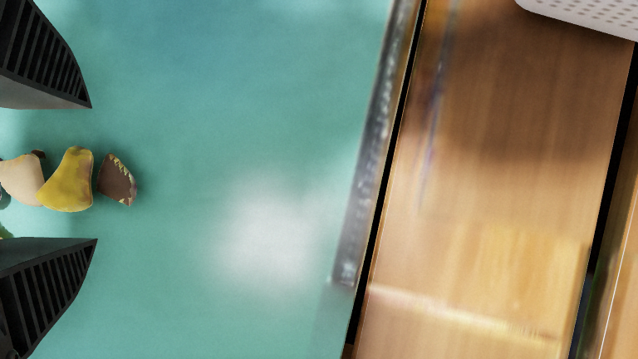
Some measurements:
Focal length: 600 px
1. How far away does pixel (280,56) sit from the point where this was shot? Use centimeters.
19.2 cm
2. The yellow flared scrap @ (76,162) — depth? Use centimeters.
18.8 cm
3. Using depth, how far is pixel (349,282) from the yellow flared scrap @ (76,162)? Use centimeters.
9.4 cm
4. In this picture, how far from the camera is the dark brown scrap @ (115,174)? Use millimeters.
192 mm
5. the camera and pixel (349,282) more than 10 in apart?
nope
